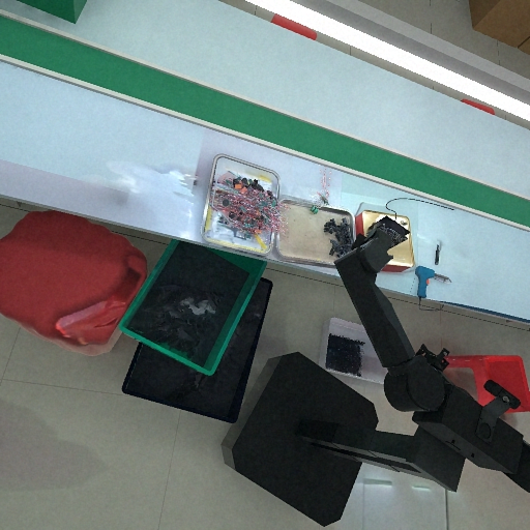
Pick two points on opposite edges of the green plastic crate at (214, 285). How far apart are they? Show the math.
Real size ≈ 40.8 cm
Edges: (149, 275), (239, 319)
Size in the image = √((239 − 149)² + (319 − 275)²) = 100 px
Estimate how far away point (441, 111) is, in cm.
210.7
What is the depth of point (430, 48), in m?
0.838
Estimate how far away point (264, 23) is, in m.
1.865
